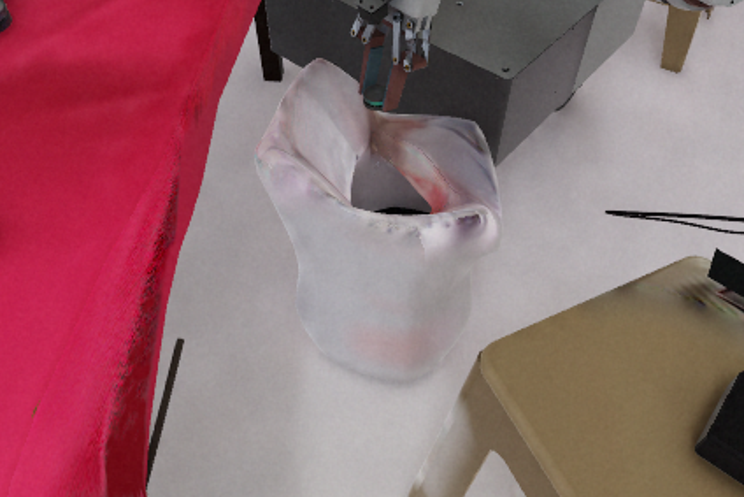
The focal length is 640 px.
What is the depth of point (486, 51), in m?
1.02
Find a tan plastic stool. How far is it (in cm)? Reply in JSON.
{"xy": [693, 438], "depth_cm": 54.4}
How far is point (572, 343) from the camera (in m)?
0.60
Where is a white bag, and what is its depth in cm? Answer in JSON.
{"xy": [376, 232], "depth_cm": 74.0}
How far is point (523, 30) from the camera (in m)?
1.06
